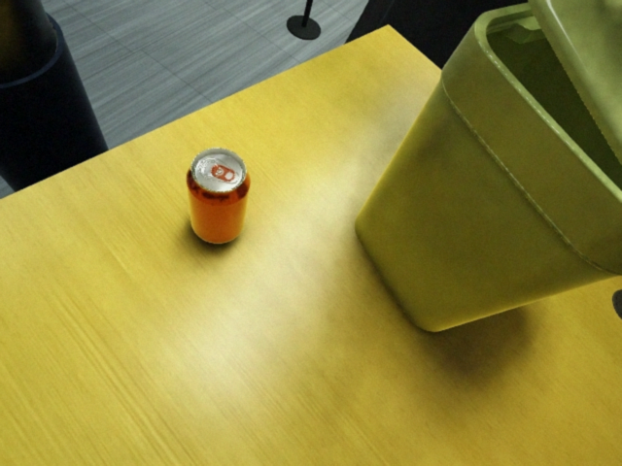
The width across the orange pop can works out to 63 millimetres.
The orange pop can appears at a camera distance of 398 millimetres.
